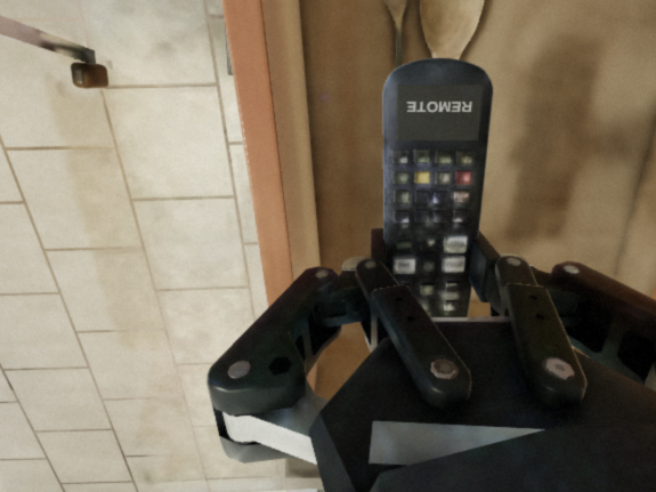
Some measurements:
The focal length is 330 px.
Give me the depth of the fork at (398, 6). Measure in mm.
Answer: I'd estimate 260 mm.
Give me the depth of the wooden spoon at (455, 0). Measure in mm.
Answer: I'd estimate 253 mm.
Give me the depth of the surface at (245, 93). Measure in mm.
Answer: I'd estimate 162 mm.
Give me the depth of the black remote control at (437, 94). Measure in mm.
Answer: I'd estimate 122 mm.
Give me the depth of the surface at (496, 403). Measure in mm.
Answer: I'd estimate 71 mm.
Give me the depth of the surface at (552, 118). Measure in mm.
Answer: I'd estimate 292 mm.
